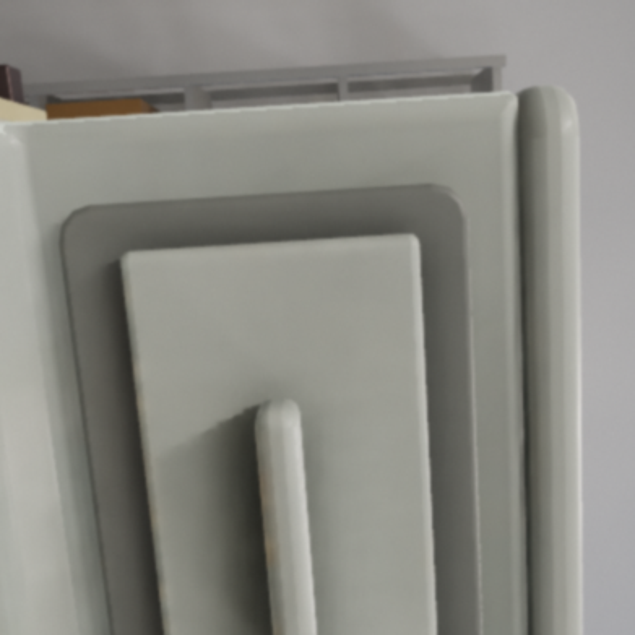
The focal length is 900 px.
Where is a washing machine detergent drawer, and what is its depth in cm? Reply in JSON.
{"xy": [246, 570], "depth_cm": 15.9}
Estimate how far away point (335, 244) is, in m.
0.147
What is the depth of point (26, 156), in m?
0.150
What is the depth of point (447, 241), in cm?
15.2
